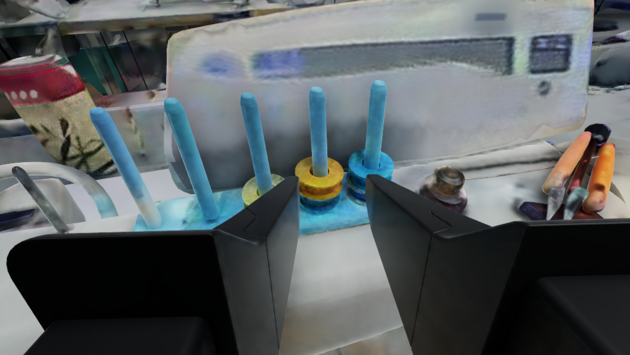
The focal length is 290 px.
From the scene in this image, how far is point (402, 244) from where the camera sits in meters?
0.077

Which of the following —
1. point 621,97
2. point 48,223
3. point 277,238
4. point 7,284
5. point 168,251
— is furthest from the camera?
point 621,97

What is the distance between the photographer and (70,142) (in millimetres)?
491

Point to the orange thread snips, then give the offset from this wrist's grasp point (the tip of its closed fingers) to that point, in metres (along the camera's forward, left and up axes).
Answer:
[600, 190], offset (0.030, -0.134, -0.002)

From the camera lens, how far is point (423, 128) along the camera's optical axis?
0.509 feet

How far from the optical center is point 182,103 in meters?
0.130

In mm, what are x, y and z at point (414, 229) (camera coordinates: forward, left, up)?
(69, -24, -12)

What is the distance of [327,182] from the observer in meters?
0.130

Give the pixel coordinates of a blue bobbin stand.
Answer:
(177, 211)

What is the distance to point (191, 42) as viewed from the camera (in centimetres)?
13.2

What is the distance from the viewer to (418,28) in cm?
15.3

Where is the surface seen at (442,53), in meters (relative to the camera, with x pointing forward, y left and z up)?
(0.156, -0.068, 0.067)

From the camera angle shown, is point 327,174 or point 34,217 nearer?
point 327,174

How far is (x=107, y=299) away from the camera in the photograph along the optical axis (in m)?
0.042

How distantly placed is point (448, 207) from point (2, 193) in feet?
0.814

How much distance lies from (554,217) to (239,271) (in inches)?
6.19

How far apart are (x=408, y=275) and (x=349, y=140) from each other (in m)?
0.085

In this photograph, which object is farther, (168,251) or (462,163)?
(462,163)

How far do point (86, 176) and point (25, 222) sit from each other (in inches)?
1.46
